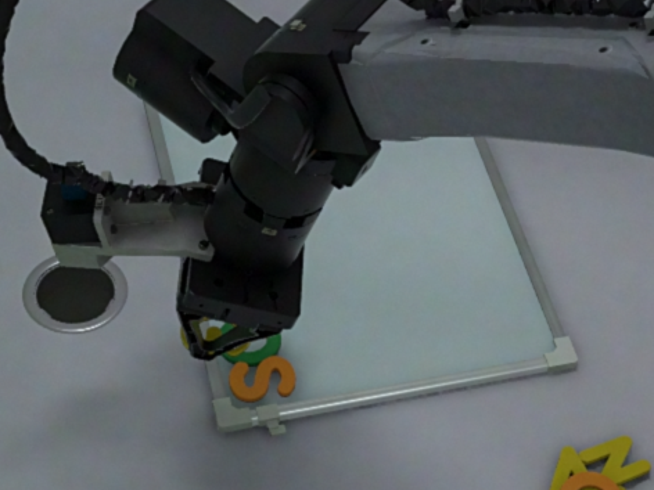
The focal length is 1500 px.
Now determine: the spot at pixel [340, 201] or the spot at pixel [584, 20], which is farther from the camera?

the spot at pixel [340, 201]

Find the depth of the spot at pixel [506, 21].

around 64.8 cm

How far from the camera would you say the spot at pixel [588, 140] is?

around 63.6 cm

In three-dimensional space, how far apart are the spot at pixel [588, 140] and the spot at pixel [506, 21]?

around 6.3 cm

